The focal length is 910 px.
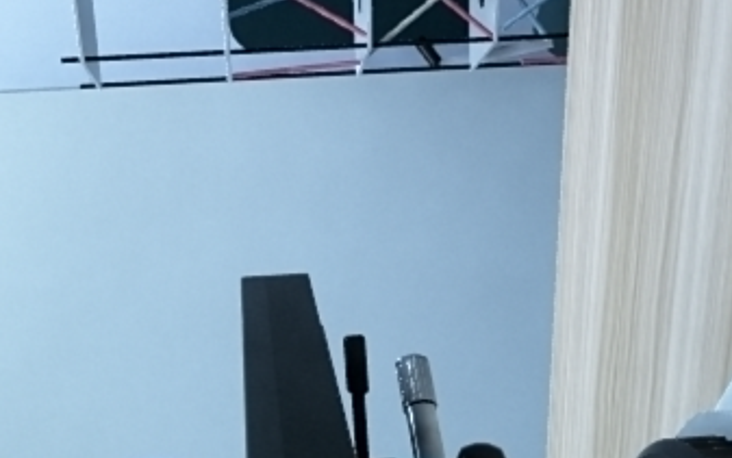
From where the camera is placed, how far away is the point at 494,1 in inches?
40.17

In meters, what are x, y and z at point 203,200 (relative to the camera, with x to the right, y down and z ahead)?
(-0.279, -0.047, 1.545)

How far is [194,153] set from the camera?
4.985ft

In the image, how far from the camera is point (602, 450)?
473 millimetres

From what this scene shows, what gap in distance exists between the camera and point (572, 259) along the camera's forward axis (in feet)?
1.66

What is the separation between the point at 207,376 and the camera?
1.64 meters

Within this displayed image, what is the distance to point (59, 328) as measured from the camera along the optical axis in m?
1.57

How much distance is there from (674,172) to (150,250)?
1277 millimetres

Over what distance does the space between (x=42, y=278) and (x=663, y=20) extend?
1.35 m

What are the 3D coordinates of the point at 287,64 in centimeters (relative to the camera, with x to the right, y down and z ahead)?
(-15.0, -30.9, 173.7)

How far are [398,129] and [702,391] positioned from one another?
1.22 m

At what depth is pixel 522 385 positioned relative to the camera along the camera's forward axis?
173.8cm

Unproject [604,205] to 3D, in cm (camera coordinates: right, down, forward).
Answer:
(11.6, -1.1, 45.7)

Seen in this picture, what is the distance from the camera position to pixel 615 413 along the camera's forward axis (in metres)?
0.45

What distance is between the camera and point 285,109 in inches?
59.85

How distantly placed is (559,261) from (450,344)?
1182mm
